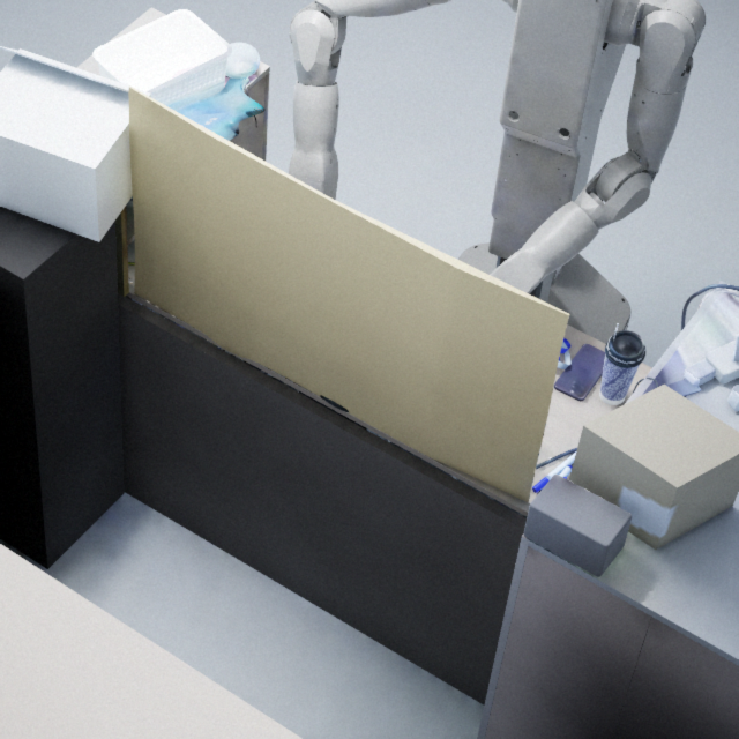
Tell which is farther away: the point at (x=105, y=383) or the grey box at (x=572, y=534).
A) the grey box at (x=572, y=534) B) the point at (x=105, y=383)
B)
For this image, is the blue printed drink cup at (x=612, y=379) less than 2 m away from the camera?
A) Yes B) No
B)
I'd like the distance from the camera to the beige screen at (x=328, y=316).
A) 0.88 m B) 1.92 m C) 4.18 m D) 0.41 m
C)
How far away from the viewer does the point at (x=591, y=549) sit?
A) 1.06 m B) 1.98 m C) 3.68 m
C)
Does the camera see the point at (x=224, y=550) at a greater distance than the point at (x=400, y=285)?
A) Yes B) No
A)
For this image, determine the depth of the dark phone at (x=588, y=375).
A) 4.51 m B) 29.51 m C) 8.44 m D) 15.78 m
A)
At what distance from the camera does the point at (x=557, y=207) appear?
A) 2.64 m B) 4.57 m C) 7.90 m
B)
